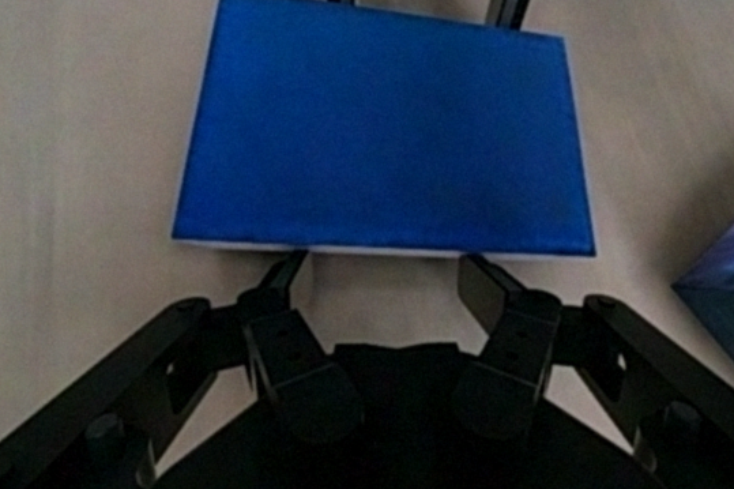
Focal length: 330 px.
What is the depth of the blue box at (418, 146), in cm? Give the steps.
True size ≈ 15.5 cm
Endpoints: (196, 113), (584, 172)
Apparent size = √((584 - 196)² + (172 - 113)²) = 392 px
Distance = focal length · true size / apparent size = 330 · 15.5 / 392 = 13.0 cm
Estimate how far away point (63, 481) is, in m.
0.054
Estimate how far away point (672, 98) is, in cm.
21.3
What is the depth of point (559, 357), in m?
0.101
